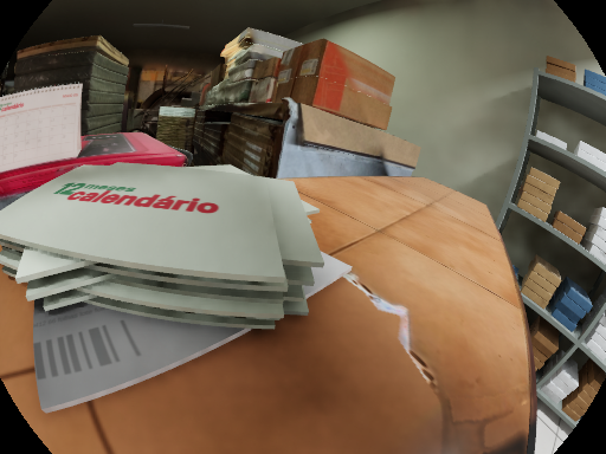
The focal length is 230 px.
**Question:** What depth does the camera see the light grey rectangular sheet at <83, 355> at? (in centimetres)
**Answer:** 5.8 cm.

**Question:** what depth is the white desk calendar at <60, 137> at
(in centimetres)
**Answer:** 21.7 cm.

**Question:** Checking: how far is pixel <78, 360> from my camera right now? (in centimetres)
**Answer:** 5.5 cm.

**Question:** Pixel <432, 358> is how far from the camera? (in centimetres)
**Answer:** 10.8 cm.

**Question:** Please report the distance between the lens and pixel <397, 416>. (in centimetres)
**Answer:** 7.5 cm.

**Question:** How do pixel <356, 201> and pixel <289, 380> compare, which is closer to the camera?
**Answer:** Pixel <289, 380>.

